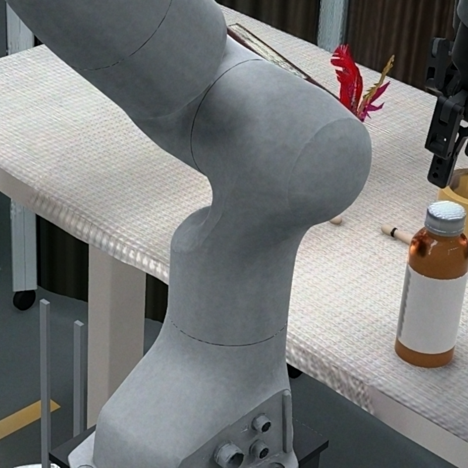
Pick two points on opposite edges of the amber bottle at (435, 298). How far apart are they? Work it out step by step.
Actual size ≈ 6.3 cm
Edges: (401, 293), (462, 303)
Size in the image = √((462 - 401)² + (303 - 293)²) = 62 px
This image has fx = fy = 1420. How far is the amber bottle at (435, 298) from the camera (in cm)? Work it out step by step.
Depth = focal length · actual size / size in the image = 1420 · 6.3 / 62 = 144.3 cm
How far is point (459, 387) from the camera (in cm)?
145.2
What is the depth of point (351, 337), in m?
1.514
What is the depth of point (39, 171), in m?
1.776
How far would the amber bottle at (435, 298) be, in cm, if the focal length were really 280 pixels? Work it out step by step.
Depth = focal length · actual size / size in the image = 280 · 6.3 / 62 = 28.5 cm
